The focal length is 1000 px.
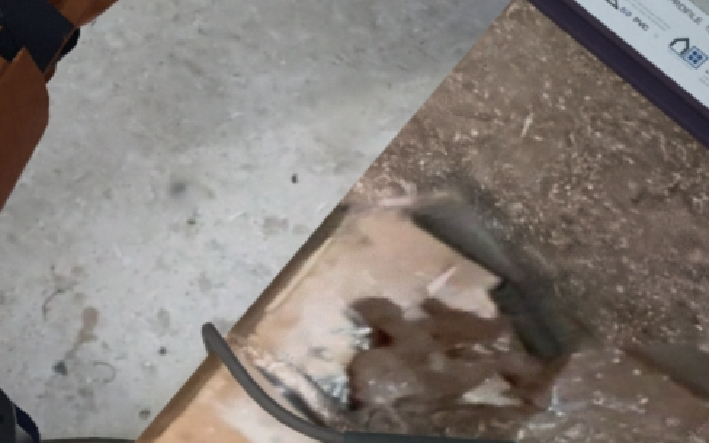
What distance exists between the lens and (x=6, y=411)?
4.017ft

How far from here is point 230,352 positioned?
0.70 meters

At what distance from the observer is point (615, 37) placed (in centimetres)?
81.0

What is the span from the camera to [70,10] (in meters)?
0.37

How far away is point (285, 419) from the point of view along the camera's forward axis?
26.68 inches

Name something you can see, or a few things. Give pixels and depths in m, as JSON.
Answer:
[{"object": "power cord", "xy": [330, 435], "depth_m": 0.678}]
